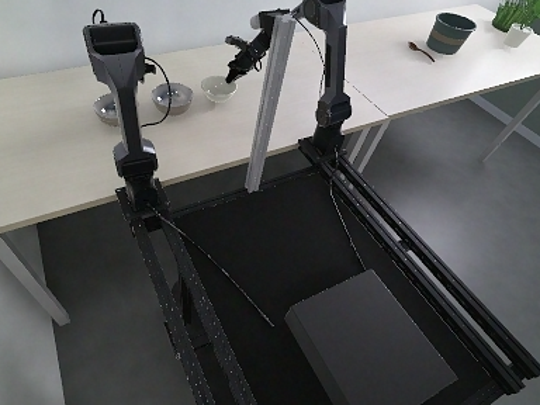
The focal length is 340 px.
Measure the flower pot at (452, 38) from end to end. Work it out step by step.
Real span ≈ 22.6 cm
Endpoints: (443, 54), (459, 14)
Span in pixels = √((459 - 443)² + (54 - 14)²) = 43 px
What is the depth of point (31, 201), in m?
0.920
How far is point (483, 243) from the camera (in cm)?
191.4
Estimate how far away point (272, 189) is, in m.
1.024
